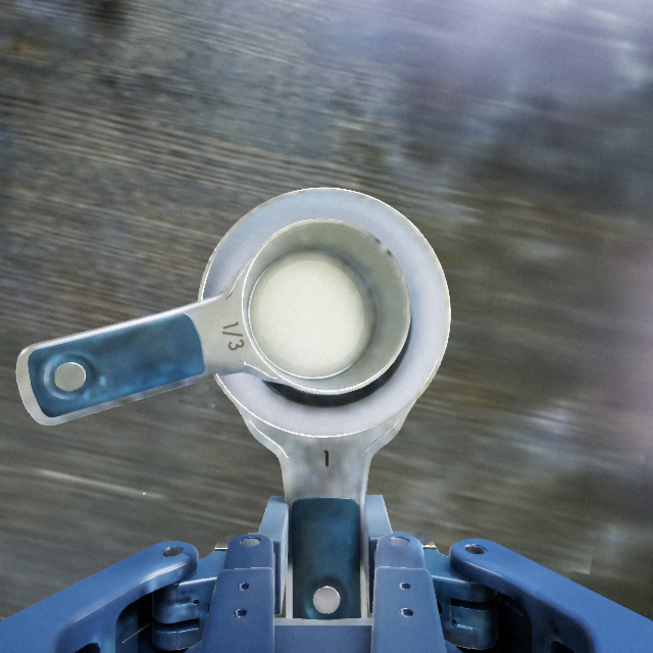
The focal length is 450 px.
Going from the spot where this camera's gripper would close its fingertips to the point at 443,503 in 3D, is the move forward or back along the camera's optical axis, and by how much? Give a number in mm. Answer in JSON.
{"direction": "forward", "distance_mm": 85}

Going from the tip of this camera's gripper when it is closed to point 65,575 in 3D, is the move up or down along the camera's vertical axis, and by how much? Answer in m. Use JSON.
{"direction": "down", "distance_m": 0.063}

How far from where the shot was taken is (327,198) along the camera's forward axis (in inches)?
6.36

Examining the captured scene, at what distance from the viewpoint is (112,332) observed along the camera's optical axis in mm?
146

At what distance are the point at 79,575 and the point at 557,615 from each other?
24.9 centimetres

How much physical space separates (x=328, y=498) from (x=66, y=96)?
0.268 metres

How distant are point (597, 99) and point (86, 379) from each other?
30.5 cm

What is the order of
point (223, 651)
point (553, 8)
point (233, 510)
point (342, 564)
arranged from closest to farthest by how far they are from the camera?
point (223, 651), point (342, 564), point (233, 510), point (553, 8)

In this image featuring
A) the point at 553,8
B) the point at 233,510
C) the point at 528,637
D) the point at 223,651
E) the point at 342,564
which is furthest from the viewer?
the point at 553,8

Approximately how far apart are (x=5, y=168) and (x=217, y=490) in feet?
0.719

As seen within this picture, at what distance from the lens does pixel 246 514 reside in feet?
0.811

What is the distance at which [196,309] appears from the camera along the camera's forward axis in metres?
0.154

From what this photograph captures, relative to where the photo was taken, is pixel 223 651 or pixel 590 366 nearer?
pixel 223 651

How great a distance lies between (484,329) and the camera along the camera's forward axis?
0.839ft

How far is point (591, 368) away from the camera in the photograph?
25.5 cm

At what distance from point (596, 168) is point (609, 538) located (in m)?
0.208

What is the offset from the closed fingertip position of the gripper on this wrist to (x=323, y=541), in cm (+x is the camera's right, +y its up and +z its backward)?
(-0.1, 0.0, 1.3)

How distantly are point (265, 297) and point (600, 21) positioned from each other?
26.6 cm

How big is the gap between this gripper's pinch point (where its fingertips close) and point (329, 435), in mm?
36

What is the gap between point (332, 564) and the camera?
15.0 centimetres

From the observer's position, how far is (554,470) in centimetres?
25.0

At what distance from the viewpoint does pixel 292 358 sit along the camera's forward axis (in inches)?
7.34

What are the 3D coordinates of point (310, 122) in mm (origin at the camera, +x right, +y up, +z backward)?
(-9, 118, -263)

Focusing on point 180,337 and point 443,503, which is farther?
point 443,503

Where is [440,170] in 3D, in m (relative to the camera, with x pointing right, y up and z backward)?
(0.066, 0.090, -0.262)

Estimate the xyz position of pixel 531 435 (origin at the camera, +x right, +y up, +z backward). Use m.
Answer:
(0.114, -0.060, -0.252)

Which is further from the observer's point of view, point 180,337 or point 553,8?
point 553,8
